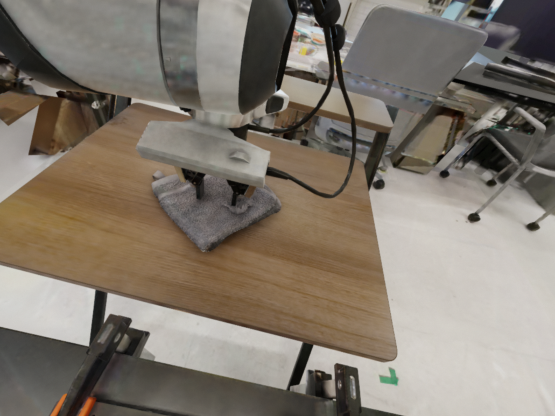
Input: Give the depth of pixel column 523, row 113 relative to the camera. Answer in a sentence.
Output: Its depth is about 138.6 centimetres.
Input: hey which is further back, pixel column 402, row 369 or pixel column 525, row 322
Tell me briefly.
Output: Looks like pixel column 525, row 322.
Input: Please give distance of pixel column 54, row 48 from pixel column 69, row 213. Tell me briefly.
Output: About 32.9 centimetres.
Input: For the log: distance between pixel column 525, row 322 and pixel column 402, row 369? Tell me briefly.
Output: approx 81.1 centimetres
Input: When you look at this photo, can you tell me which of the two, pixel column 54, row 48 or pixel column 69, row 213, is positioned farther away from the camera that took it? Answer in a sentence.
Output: Pixel column 69, row 213, it's more distant.
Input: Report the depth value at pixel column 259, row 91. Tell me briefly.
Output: Looks like 15.1 centimetres.
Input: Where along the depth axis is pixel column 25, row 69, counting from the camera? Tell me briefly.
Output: Estimated at 12.9 centimetres.
